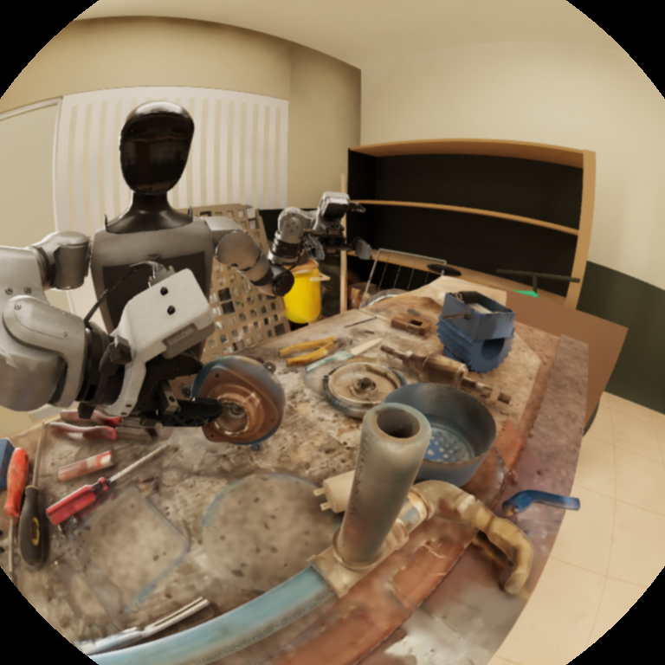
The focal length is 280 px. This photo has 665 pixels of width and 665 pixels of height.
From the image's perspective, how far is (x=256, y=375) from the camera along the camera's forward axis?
25.7 centimetres

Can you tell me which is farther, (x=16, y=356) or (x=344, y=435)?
(x=344, y=435)

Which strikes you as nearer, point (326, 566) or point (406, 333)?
point (326, 566)

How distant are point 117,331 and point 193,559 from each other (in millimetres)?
193

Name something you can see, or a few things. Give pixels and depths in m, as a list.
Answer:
- motor rotor [452, 368]: 0.365 m
- blue motor stator housing [465, 330]: 0.402 m
- red screwdriver [72, 504]: 0.152 m
- red handled pliers [125, 429]: 0.264 m
- rusty blue housing [259, 390]: 0.254 m
- yellow handled pliers [326, 345]: 0.482 m

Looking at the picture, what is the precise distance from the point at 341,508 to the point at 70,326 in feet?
0.78

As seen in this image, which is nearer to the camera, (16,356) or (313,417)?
(16,356)

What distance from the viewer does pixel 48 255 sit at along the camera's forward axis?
210mm

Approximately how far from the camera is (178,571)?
0.473ft

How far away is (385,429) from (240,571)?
0.18 metres

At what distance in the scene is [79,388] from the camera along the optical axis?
0.371 feet

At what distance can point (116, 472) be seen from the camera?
0.22 m

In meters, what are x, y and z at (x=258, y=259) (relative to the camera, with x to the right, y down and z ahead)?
(-0.143, -0.141, 0.515)

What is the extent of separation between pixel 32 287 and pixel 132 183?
26.1 cm

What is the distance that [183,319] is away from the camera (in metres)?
0.15

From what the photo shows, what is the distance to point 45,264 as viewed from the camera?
0.678 ft

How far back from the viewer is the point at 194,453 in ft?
0.88

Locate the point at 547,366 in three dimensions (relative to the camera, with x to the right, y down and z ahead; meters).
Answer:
(0.428, 0.068, 0.440)
